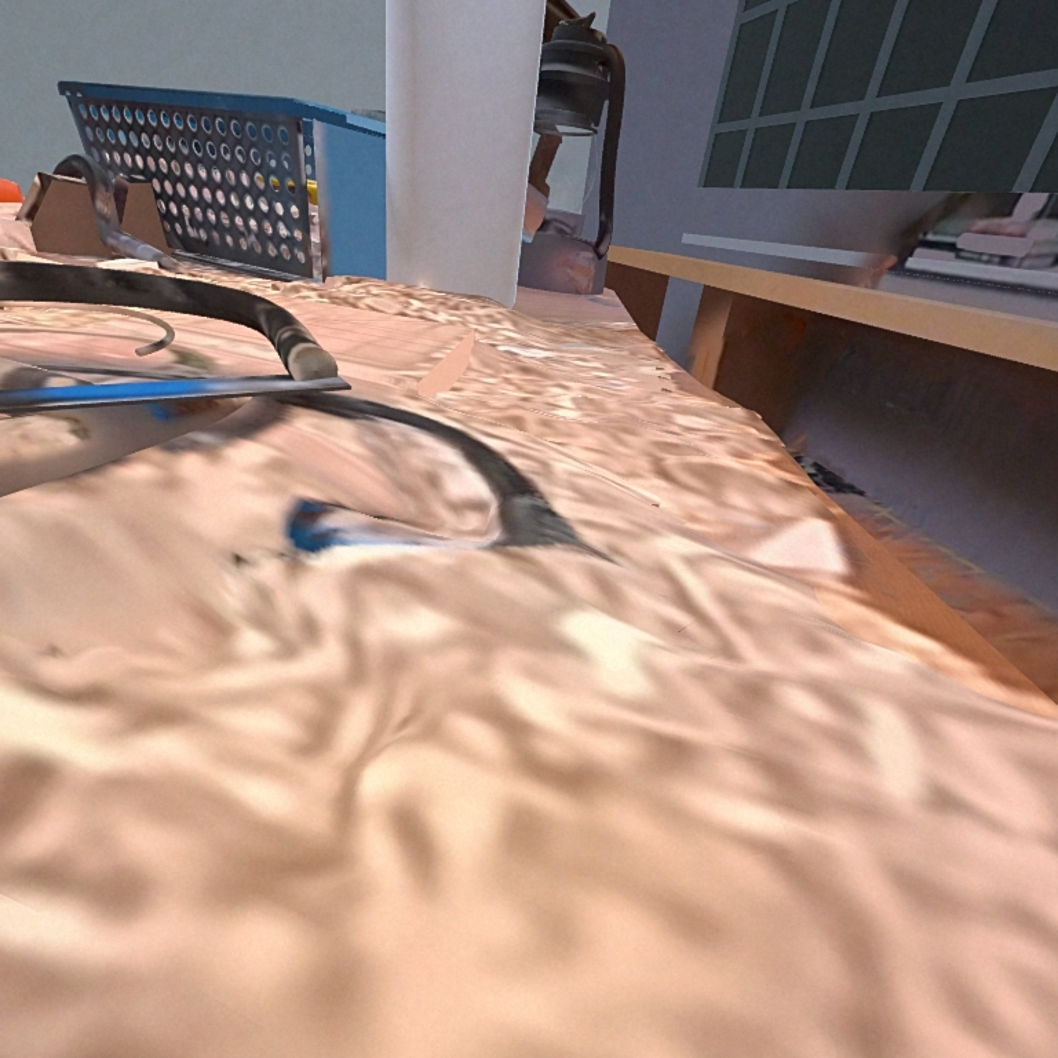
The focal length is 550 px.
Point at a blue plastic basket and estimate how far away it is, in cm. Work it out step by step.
Location: (346, 183)
Edges: (215, 265), (228, 92)
Apparent size = √((228 - 215)² + (265 - 92)²) = 173 px
Physical size ≈ 14.6 cm
Distance = focal length · physical size / apparent size = 550 · 14.6 / 173 = 46.4 cm
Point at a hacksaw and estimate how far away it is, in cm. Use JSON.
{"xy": [51, 283], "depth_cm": 16.6}
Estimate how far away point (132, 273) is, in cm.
17.4
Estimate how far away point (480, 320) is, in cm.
39.0
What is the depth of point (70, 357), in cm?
17.2
